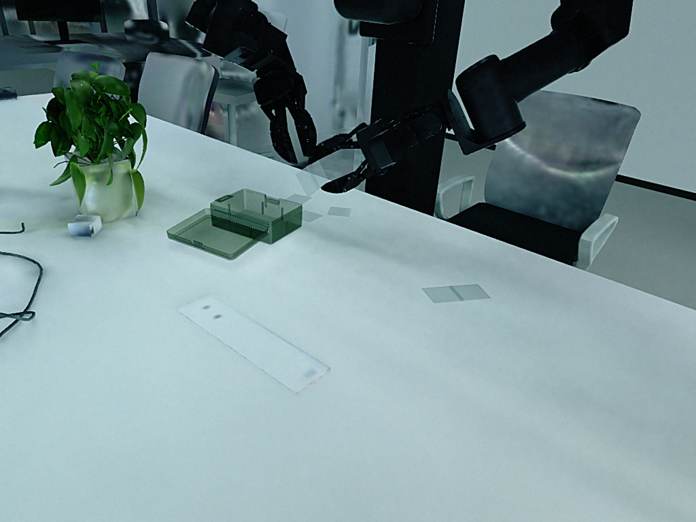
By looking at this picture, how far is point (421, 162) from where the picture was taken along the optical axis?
53.71 inches

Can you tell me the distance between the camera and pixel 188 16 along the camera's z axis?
116.0cm

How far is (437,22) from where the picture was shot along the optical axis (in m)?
1.199

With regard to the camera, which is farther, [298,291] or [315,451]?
[298,291]

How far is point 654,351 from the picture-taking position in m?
0.784

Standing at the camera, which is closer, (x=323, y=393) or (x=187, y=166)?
(x=323, y=393)

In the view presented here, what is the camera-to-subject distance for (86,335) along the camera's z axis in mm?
743

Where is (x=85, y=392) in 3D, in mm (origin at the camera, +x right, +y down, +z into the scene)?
(-325, 163, 644)

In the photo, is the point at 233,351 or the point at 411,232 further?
the point at 411,232

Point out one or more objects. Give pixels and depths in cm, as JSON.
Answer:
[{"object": "green potted plant", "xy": [83, 113], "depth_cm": 92.2}, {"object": "small block", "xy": [86, 230], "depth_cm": 100.3}]

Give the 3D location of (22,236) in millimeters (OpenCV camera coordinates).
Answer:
(-628, -48, 1001)

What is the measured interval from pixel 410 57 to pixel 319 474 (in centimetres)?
99.2

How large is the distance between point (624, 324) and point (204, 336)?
0.667 metres

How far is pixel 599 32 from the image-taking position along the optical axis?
0.813m

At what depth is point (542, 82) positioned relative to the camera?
83.2 cm

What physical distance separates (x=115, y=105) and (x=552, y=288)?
36.06 inches

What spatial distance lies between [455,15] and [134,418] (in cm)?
112.2

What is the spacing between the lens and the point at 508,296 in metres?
0.904
